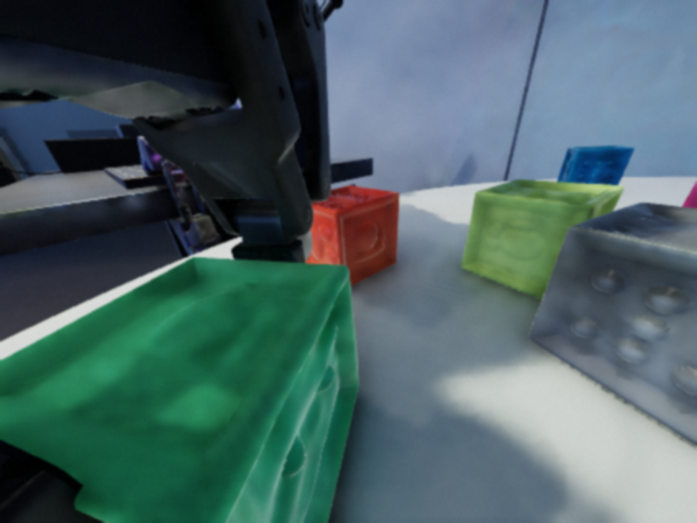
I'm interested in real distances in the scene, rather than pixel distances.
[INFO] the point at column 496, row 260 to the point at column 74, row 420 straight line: 0.176 meters
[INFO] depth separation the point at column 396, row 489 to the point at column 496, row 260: 0.082 meters
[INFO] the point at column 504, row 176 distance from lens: 0.933 meters
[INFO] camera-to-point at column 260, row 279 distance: 0.067 meters
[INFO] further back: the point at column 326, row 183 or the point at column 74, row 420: The point at column 326, row 183
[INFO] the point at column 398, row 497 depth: 0.062 meters
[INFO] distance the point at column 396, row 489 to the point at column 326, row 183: 0.094 meters
